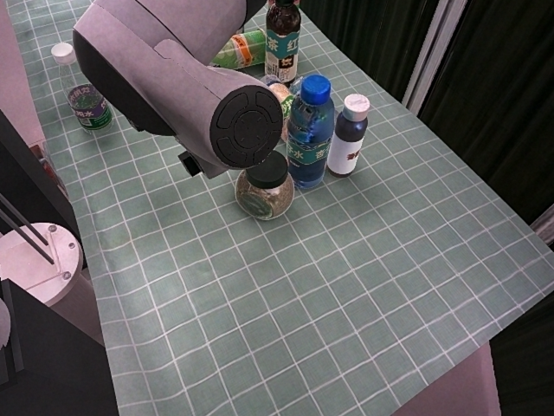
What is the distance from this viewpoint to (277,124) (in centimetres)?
33.6

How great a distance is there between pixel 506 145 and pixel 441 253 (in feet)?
1.703

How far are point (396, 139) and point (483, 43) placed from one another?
39.0 cm

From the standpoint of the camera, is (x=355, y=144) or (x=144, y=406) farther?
(x=355, y=144)

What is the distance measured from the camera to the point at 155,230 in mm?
628

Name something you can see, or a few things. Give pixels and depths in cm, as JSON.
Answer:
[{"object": "blue drink bottle", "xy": [312, 148], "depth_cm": 59.0}]

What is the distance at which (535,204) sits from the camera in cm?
98.3

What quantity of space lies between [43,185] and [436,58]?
1.047 meters

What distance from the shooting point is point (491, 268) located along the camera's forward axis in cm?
61.4

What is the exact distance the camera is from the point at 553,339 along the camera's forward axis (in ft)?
3.194

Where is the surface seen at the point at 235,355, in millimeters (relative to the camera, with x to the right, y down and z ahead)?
(-55, 197, 532)

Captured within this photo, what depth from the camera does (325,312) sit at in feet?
1.865

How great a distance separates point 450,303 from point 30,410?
2.238ft

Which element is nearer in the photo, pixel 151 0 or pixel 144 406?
pixel 151 0

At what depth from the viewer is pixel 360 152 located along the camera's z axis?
0.728m

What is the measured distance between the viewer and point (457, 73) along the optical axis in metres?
1.006

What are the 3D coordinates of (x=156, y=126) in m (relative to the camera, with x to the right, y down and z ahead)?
(-0.102, -0.068, 0.337)

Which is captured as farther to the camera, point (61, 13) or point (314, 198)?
point (61, 13)
